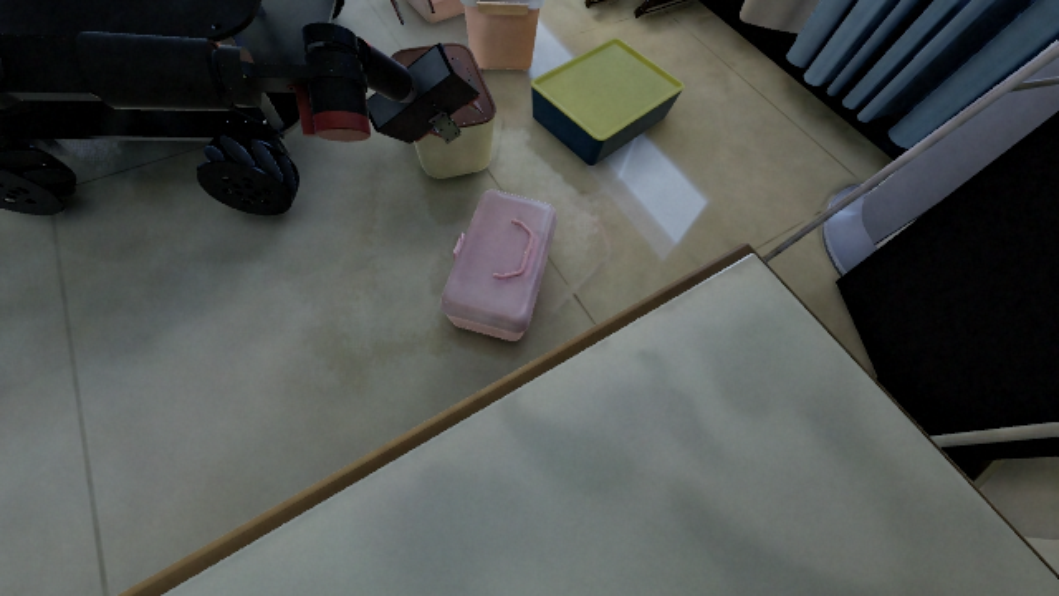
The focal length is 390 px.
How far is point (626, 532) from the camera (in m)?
0.21
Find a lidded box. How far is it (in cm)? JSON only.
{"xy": [594, 151], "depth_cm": 86.0}
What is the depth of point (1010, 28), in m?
0.70
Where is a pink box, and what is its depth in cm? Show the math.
Position in the image: (498, 227)
Edges: (479, 332), (517, 195)
Span in pixels = sqrt((517 - 479)^2 + (332 - 195)^2) = 142 px
True span: about 25.6 cm
Distance from the camera = focal length * true span / span in pixels = 390 * 25.6 / 142 = 70.3 cm
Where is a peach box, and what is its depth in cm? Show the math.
Position in the image: (508, 47)
Edges: (468, 35), (535, 35)
Span in pixels = 535 - 468 = 67 px
True span: about 16.3 cm
Distance from the camera = focal length * true span / span in pixels = 390 * 16.3 / 67 = 94.9 cm
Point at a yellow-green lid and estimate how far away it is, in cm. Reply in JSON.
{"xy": [598, 75], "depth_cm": 92.5}
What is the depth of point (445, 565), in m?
0.20
